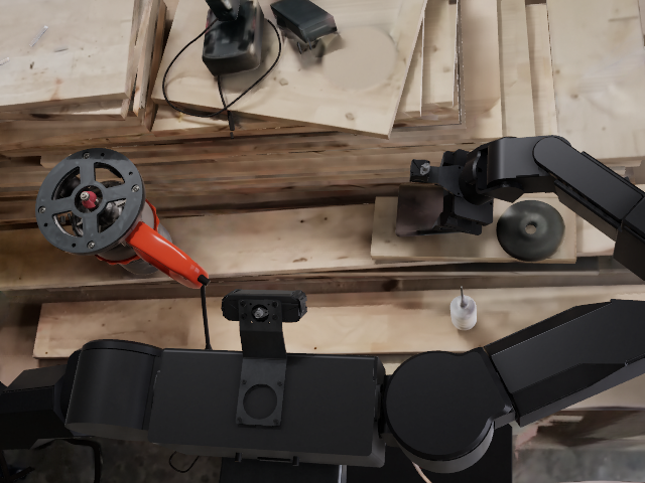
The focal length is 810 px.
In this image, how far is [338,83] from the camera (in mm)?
1188

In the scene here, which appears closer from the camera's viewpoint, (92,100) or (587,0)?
(92,100)

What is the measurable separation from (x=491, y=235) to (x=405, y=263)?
0.464 feet

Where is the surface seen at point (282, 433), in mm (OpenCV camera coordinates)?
(-44, 214, 900)

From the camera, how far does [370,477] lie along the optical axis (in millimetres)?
1832

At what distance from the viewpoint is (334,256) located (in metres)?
1.32

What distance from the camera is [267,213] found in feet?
4.49

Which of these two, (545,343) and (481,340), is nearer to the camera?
(545,343)

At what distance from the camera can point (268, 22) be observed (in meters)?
1.25

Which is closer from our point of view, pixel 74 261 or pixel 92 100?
pixel 92 100

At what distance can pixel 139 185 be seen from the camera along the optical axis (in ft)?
3.84

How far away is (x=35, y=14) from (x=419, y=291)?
741 millimetres

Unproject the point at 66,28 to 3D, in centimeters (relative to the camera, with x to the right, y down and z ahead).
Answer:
(-38.0, -31.5, 119.6)

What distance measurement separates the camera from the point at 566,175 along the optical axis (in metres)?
1.01

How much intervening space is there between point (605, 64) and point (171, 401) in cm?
87.7

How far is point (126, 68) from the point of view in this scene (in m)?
1.15

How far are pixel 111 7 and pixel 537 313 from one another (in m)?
0.81
